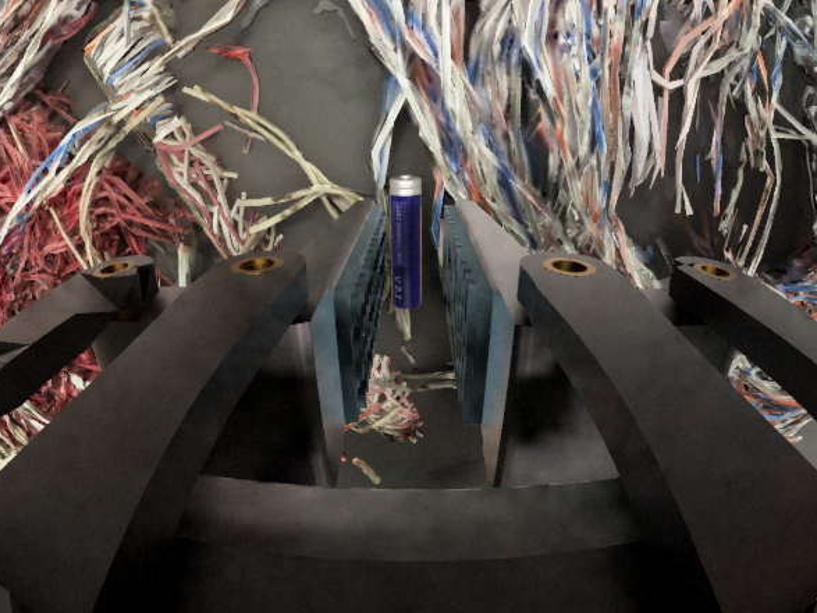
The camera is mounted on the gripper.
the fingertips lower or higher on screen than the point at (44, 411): higher
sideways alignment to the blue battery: left by 0.003 meters
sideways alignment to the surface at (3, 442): left by 0.230 meters
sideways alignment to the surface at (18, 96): left by 0.167 meters
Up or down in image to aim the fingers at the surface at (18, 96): up
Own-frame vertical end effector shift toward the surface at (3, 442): down
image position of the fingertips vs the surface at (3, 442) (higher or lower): higher
